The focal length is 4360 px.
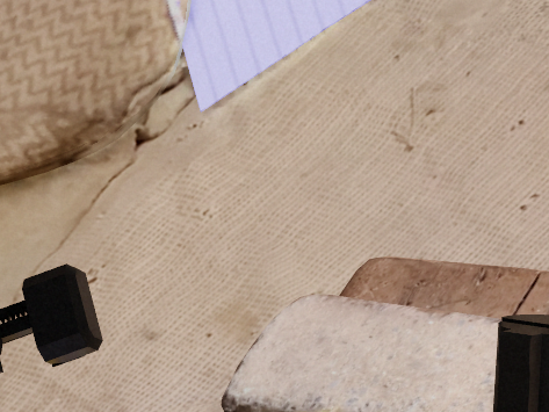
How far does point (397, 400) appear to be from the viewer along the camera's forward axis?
271.0 cm

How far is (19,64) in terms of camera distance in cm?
368.4

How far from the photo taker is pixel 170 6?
3.706 meters

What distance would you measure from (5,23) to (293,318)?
3.196 ft

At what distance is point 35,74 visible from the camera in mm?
3673

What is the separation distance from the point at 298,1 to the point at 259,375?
0.939 m

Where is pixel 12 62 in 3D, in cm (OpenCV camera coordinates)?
(-22.2, -12.2, 368.6)

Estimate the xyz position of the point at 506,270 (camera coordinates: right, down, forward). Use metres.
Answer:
(0.153, 0.043, 2.878)

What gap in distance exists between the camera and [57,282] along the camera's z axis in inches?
118.93

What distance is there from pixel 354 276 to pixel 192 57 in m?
0.768

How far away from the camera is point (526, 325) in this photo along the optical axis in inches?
89.88

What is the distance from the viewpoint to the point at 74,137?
361.6 centimetres

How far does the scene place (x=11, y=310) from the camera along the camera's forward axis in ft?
9.985
